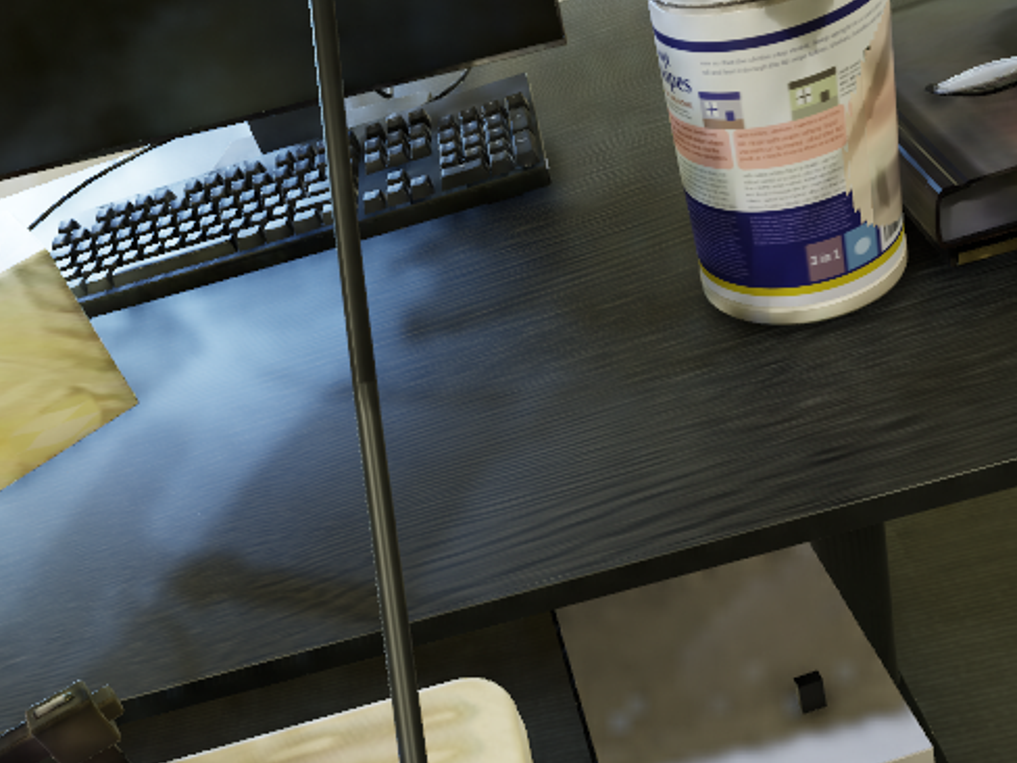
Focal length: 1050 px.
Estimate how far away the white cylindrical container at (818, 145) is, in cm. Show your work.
Actual size ~ 10.5 cm
Endpoints: (677, 154), (898, 140)
Size in the image = sqrt((898 - 677)**2 + (154 - 140)**2) = 221 px
Depth = focal length * actual size / size in the image = 1050 * 10.5 / 221 = 49.9 cm
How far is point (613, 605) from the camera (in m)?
0.815
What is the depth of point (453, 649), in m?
1.422
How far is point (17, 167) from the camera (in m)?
0.911
